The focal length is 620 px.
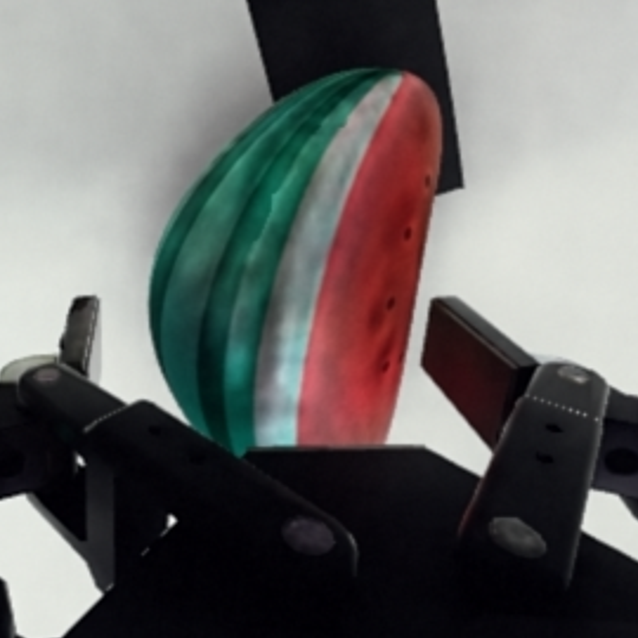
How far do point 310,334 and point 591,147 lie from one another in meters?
0.12

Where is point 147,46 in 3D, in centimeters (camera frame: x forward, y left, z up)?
(15.9, 4.8, 7.8)

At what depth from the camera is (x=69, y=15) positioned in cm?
15.0

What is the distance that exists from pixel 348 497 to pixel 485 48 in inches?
5.62

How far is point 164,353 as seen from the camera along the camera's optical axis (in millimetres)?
154

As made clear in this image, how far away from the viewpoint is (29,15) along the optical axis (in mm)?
147

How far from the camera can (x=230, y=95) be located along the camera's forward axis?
0.564 feet

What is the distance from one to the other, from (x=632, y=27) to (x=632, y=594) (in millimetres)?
162

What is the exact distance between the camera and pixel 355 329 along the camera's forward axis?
15.3cm

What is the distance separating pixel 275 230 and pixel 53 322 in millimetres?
93

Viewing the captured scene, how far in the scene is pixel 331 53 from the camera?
174 mm

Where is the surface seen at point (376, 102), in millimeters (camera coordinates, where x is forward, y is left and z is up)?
(146, -11, 51)

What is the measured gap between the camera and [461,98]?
0.625ft

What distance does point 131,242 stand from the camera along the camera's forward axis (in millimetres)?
183

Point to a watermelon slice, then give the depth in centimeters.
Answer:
[239,261], 13.9 centimeters
